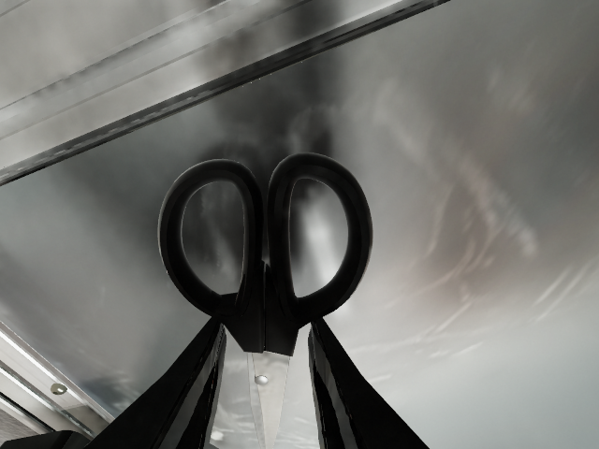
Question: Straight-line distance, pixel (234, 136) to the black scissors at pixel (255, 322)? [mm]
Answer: About 73 mm.

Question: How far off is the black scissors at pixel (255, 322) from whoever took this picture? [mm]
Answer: About 83 mm.

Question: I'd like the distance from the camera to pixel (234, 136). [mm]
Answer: I'd estimate 90 mm.

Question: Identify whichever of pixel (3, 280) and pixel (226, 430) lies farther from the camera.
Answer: The more distant is pixel (226, 430).

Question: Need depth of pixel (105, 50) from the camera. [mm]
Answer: It's roughly 73 mm from the lens.

